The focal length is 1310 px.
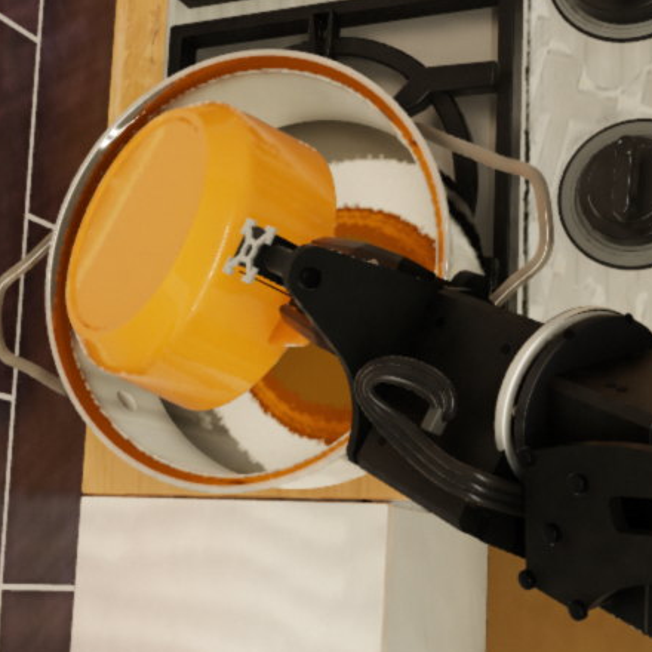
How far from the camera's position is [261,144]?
377 millimetres

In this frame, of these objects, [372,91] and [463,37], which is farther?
[463,37]

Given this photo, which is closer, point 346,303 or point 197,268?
point 346,303

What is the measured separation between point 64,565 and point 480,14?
0.263 metres

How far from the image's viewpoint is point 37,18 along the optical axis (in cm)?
51.1

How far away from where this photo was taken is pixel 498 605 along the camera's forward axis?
0.593 m

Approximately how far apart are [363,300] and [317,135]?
179 millimetres

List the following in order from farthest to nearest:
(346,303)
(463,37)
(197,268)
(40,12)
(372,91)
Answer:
(40,12) > (463,37) > (372,91) > (197,268) > (346,303)

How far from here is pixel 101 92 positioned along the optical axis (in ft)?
1.809

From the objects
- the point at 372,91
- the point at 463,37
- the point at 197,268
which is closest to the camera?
the point at 197,268

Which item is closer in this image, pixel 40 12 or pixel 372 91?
pixel 372 91

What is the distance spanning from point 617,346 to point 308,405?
190 millimetres

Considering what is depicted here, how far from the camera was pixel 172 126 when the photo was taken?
39.7 cm

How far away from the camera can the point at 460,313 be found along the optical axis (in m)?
0.296

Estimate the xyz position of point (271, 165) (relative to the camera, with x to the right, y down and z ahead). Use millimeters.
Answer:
(-15, -46, 375)

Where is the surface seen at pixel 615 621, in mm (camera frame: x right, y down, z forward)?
(126, 128, 572)

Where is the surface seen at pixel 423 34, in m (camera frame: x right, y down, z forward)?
(0.035, -0.106, 0.484)

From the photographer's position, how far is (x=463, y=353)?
0.290 m

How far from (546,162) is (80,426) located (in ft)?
0.696

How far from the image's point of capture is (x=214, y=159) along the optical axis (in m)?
0.368

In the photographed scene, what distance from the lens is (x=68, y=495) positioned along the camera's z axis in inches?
20.39

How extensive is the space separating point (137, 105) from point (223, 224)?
0.092 meters

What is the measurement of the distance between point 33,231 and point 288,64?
141mm
